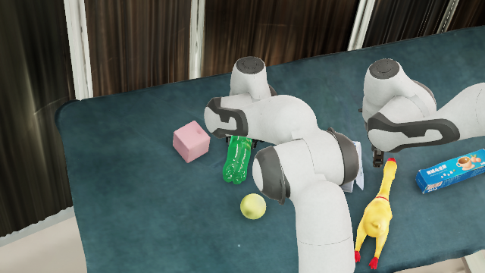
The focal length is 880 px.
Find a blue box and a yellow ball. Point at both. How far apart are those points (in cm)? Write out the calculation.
Blue box: at (465, 162), depth ≈ 238.7 cm
Yellow ball: at (255, 205), depth ≈ 224.8 cm
Difference in the image plane ≈ 58.3 cm
Depth difference = 238.7 − 224.8 = 13.9 cm
Total distance = √(difference in the image plane² + depth difference²) = √(58.3² + 13.9²) = 59.9 cm
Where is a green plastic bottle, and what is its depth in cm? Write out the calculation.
Position in the image: (239, 155)
Edges: (226, 157), (248, 162)
Span in pixels = √((248 − 226)² + (162 − 157)²) = 23 px
Actual span ≈ 5.9 cm
Distance from the camera = focal length × actual span / span in pixels = 880 × 5.9 / 23 = 225.7 cm
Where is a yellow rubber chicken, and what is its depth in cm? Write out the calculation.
Position in the image: (375, 212)
Edges: (366, 207), (391, 216)
Span in pixels = √((391 − 366)² + (216 − 207)²) = 27 px
Actual span ≈ 7.1 cm
Distance from the camera = focal length × actual span / span in pixels = 880 × 7.1 / 27 = 231.4 cm
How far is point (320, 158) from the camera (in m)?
1.735
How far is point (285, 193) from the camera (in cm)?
171.6
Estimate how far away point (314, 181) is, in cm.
171.5
